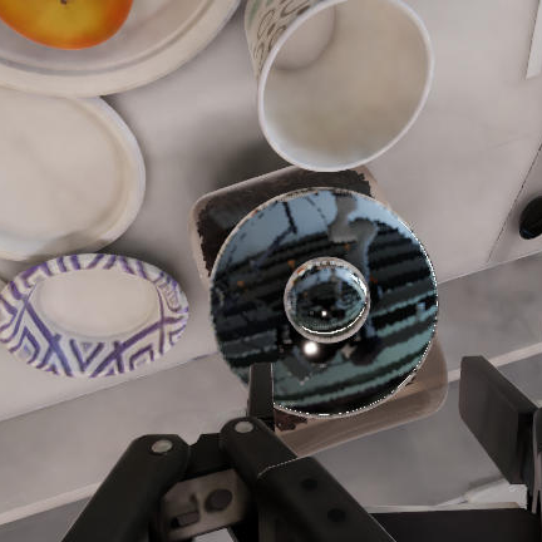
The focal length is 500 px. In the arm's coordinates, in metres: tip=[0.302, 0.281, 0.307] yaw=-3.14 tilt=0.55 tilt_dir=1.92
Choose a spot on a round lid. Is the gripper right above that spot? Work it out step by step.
Round lid: pixel (320, 336)
Where the gripper would land: (233, 85)
Gap right in the picture ≈ 0.007 m
Gap up in the picture ≈ -0.051 m
Picture right, in the arm's axes = (cos(yaw), sin(yaw)) = (cos(-3.14), sin(-3.14)) = (-1.000, -0.002)
Picture up, in the arm's axes = (-sin(yaw), cos(yaw)) = (0.002, -1.000)
Move = gap right * picture right + gap up * picture up = 0.007 * (-1.000, -0.002) + (-0.051) * (0.002, -1.000) = (-0.007, 0.051) m
Goal = tip + move = (0.302, 0.281) + (-0.007, 0.051) = (0.295, 0.332) m
Length of the move = sqrt((-0.007)^2 + 0.051^2) = 0.051 m
Lined up (within 0.02 m)? 0.051 >= 0.02, so no
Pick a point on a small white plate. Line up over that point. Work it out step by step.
Small white plate: pixel (59, 196)
Where the gripper would land: (233, 85)
Gap right in the picture ≈ -0.133 m
Gap up in the picture ≈ -0.066 m
Picture right, in the arm's axes = (cos(yaw), sin(yaw)) = (cos(-3.14), sin(-3.14)) = (-1.000, -0.002)
Picture up, in the arm's axes = (-sin(yaw), cos(yaw)) = (0.002, -1.000)
Move = gap right * picture right + gap up * picture up = -0.133 * (-1.000, -0.002) + (-0.066) * (0.002, -1.000) = (0.133, 0.066) m
Goal = tip + move = (0.302, 0.281) + (0.133, 0.066) = (0.435, 0.347) m
Length of the move = sqrt(0.133^2 + 0.066^2) = 0.148 m
Lined up before the move (within 0.02 m)? 0.148 >= 0.02, so no
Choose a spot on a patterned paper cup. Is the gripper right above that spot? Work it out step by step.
Patterned paper cup: pixel (333, 100)
Where the gripper would land: (233, 85)
Gap right in the picture ≈ 0.053 m
Gap up in the picture ≈ 0.007 m (measured parallel to the ground, though from here the point appears below the landing spot)
Picture right, in the arm's axes = (cos(yaw), sin(yaw)) = (cos(-3.14), sin(-3.14)) = (-1.000, -0.002)
Picture up, in the arm's axes = (-sin(yaw), cos(yaw)) = (0.002, -1.000)
Move = gap right * picture right + gap up * picture up = 0.053 * (-1.000, -0.002) + 0.007 * (0.002, -1.000) = (-0.053, -0.007) m
Goal = tip + move = (0.302, 0.281) + (-0.053, -0.007) = (0.249, 0.274) m
Length of the move = sqrt((-0.053)^2 + (-0.007)^2) = 0.053 m
Lined up (within 0.02 m)? 0.053 >= 0.02, so no
